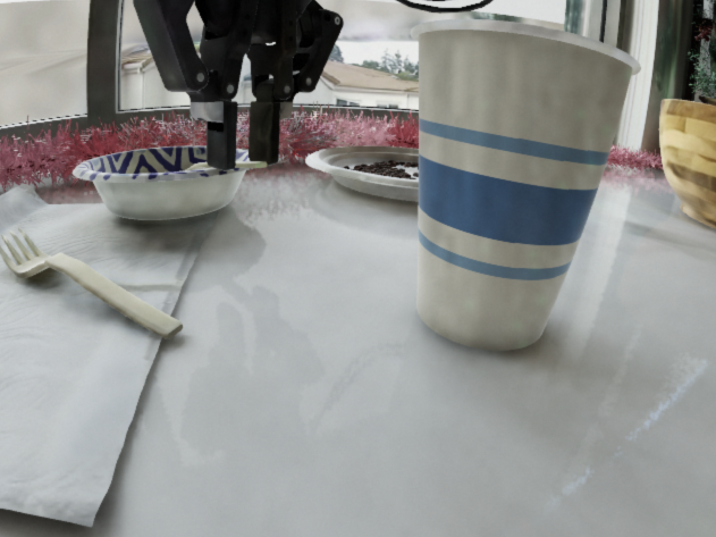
Tell me if the cream fork at pixel (142, 315) is nearer to the camera than 6 cm. (yes/no)
No.
Depth to the paper bowl at pixel (123, 184), please. Measure in centimeters. Tell me briefly.
About 23 cm.
Is the white patterned paper cup at pixel (542, 105) more remote from the camera than the red tinsel garland at pixel (27, 164)? (yes/no)
No.
